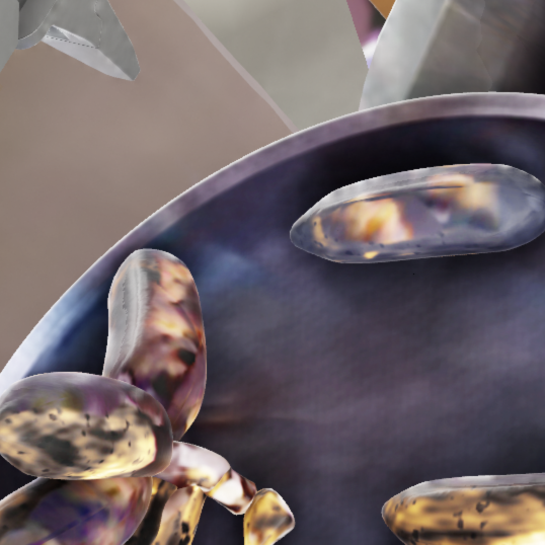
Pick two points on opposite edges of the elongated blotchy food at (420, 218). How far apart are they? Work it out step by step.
Real size ≈ 2.7 cm
Edges: (416, 169), (424, 258)
Size in the image = √((424 − 416)² + (258 − 169)²) = 89 px
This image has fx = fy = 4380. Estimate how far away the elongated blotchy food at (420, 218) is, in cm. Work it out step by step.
Distance from the camera = focal length × real size / size in the image = 4380 × 2.7 / 89 = 132.9 cm
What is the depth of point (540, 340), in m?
1.296
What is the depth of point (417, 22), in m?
1.651
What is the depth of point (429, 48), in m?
1.626
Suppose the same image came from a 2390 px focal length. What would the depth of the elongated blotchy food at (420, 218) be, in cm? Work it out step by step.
Distance from the camera = focal length × real size / size in the image = 2390 × 2.7 / 89 = 72.5 cm
